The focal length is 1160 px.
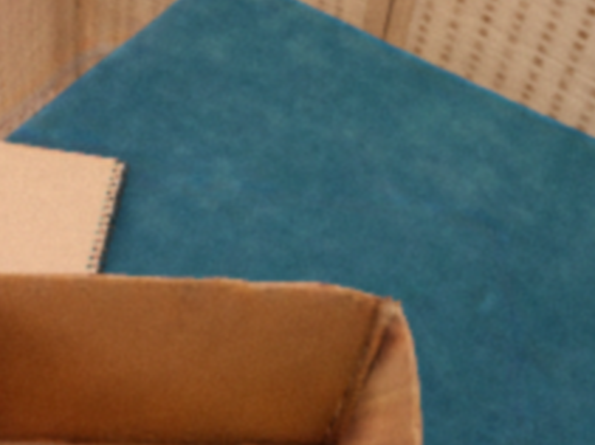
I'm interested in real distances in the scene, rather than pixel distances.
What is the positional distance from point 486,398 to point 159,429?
22.5 centimetres

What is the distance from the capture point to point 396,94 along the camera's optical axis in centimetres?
99.4

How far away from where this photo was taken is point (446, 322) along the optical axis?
82.0 cm

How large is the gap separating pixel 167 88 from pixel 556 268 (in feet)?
1.127

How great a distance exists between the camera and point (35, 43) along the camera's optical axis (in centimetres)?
174.8

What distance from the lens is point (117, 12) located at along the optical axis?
5.882 feet

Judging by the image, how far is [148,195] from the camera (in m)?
0.868

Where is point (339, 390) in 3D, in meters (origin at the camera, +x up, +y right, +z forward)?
(-0.098, 0.025, 0.678)

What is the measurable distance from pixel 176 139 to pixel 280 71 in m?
0.129

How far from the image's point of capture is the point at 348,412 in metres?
0.687

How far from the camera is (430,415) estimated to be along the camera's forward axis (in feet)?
2.496

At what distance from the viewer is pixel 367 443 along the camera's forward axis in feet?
2.139

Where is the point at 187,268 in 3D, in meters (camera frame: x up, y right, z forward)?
(-0.033, -0.079, 0.822)

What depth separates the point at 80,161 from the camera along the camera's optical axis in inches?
34.26

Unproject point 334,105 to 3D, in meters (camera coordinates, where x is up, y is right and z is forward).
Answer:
(0.097, 0.030, 0.973)

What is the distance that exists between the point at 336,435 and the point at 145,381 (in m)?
0.125
